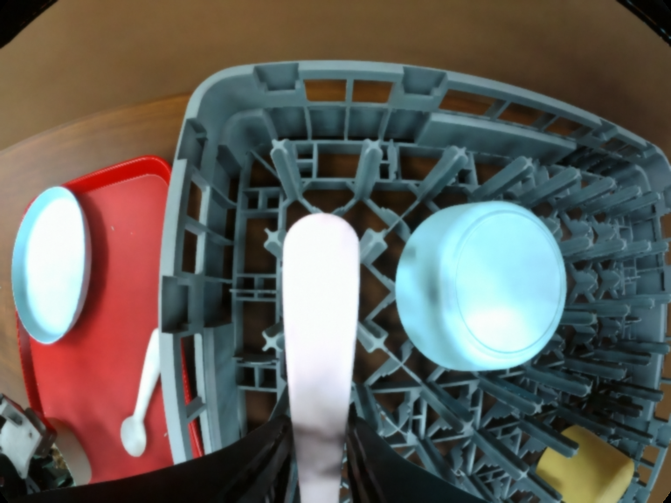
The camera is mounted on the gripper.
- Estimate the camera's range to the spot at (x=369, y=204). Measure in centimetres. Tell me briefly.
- About 22.7 cm from the camera.
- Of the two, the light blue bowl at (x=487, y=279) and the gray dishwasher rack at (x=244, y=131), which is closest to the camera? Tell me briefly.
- Should be the light blue bowl.
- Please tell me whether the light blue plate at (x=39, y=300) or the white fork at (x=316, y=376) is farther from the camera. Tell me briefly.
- The light blue plate is more distant.
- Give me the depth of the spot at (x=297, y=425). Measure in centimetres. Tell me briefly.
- Maybe 6.9 cm.
